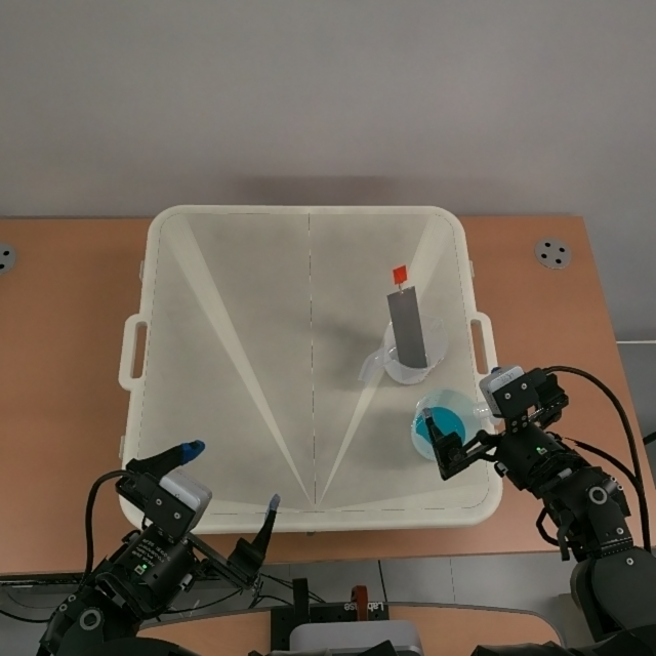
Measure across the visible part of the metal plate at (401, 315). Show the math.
True size ≈ 4.3 cm
Edges: (391, 320), (419, 315)
Apparent size = √((419 − 391)² + (320 − 315)²) = 28 px
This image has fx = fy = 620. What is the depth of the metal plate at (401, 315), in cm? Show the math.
Distance from the camera = focal length × true size ÷ apparent size = 620 × 4.3 ÷ 28 = 95.2 cm
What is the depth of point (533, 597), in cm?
174.2
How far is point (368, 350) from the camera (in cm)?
97.5
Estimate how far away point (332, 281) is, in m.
1.03
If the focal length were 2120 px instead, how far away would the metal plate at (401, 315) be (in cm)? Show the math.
Distance from the camera = focal length × true size ÷ apparent size = 2120 × 4.3 ÷ 28 = 325.6 cm
